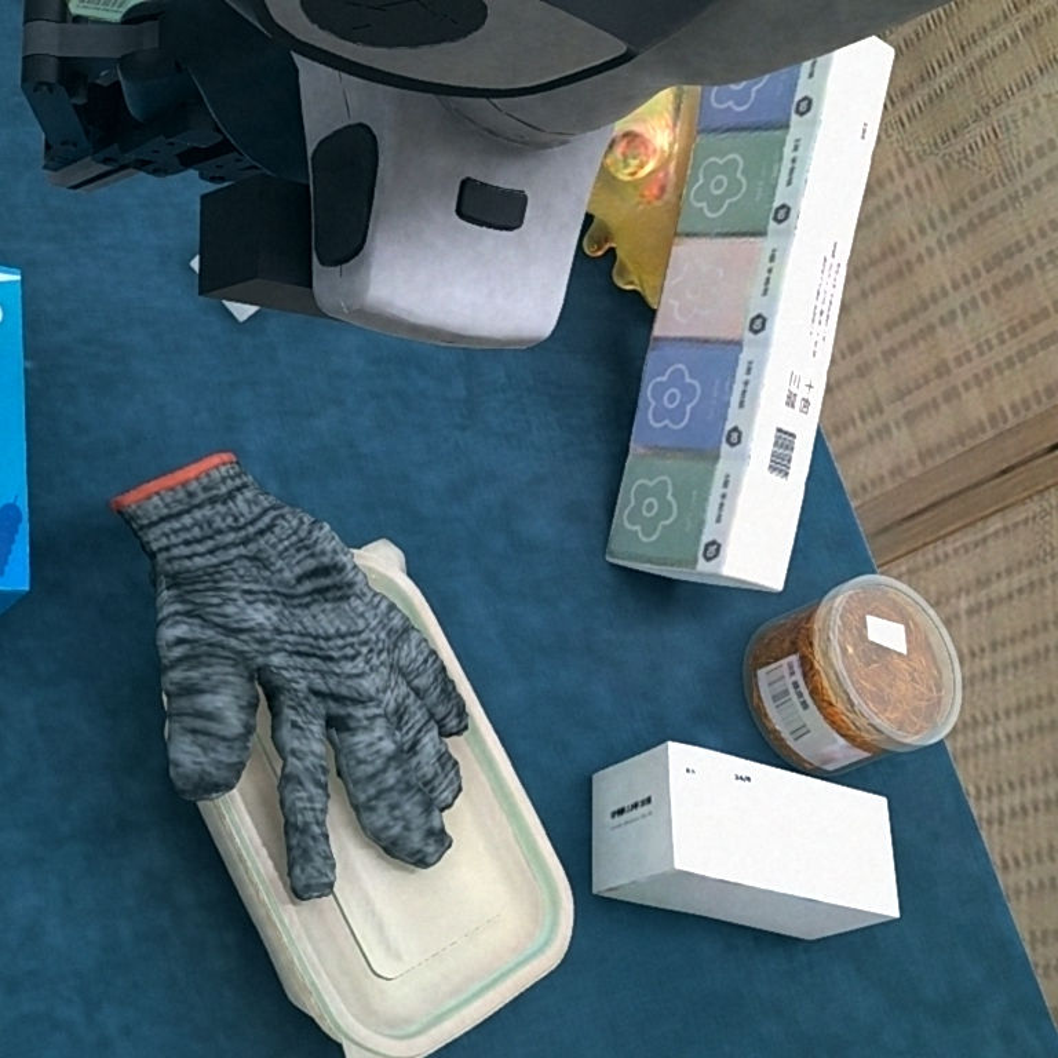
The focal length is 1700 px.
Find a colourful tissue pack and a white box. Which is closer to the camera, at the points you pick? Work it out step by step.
Colourful tissue pack: pixel (693, 437), depth: about 80.6 cm
White box: pixel (695, 858), depth: about 71.6 cm
Depths: 71.6 < 80.6
Answer: white box
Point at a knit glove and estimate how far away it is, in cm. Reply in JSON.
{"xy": [230, 612], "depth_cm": 61.9}
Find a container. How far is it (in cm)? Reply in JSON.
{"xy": [247, 882], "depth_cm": 62.2}
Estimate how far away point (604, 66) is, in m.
0.32
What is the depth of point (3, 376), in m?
0.65
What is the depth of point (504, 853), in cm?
67.1
